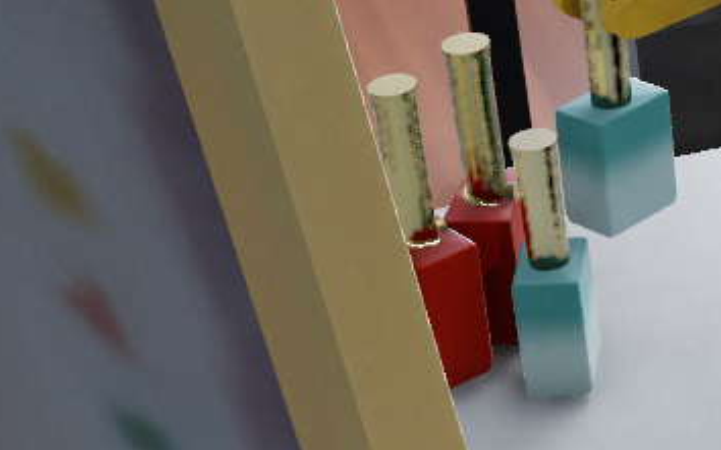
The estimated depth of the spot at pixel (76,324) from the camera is 0.622 metres.
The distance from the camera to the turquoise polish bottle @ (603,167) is 1.119 metres.
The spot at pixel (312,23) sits 0.533 metres from the camera.
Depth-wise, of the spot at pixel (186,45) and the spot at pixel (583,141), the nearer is the spot at pixel (186,45).
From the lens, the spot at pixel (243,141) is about 0.540 metres away.
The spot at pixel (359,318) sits 0.555 metres from the camera.
